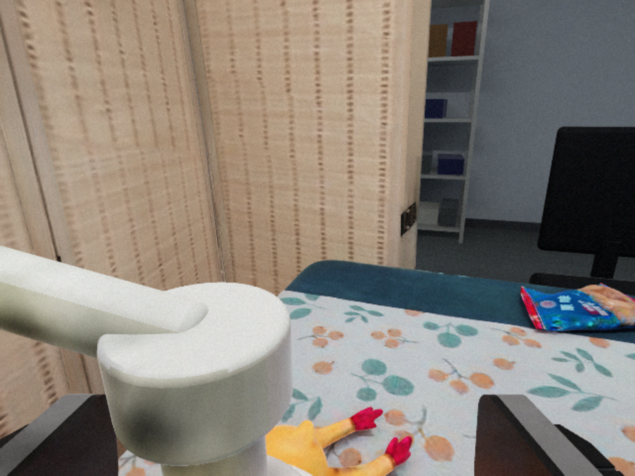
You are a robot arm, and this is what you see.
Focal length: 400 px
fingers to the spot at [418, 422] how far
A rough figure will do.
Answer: ~15 inches
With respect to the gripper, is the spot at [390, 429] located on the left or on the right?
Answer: right
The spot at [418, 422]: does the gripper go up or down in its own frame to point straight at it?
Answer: down
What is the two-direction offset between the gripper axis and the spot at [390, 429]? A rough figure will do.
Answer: 3 inches to the right, 8 inches down
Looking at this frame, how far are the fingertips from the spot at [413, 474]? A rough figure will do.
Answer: ~13 inches
